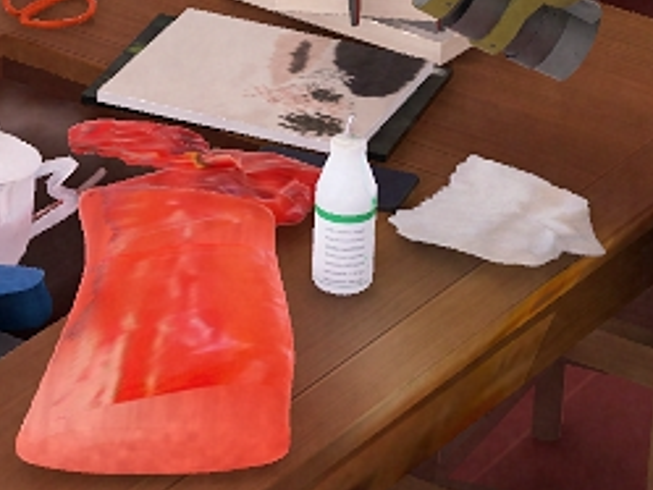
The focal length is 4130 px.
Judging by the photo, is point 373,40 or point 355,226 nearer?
point 355,226

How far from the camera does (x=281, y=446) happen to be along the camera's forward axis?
329.8cm

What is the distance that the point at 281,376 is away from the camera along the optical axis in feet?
11.039

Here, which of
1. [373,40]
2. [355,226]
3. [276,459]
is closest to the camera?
[276,459]

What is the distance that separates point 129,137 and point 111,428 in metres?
0.525

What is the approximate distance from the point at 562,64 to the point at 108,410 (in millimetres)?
508

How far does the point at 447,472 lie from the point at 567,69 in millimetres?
1088

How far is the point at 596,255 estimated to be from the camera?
3.615 metres

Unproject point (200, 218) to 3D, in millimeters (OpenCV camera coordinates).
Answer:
(-109, -23, 3580)

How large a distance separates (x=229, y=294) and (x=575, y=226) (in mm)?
366

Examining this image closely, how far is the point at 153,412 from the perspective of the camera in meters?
3.284

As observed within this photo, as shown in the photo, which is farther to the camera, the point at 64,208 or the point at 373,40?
the point at 373,40

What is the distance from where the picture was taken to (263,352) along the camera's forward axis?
338.4cm

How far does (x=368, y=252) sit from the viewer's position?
140.14 inches

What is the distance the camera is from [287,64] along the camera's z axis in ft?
12.872

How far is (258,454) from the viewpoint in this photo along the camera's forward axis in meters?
3.291

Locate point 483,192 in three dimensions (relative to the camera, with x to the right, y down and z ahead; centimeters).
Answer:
(14.1, -4.7, 372.2)
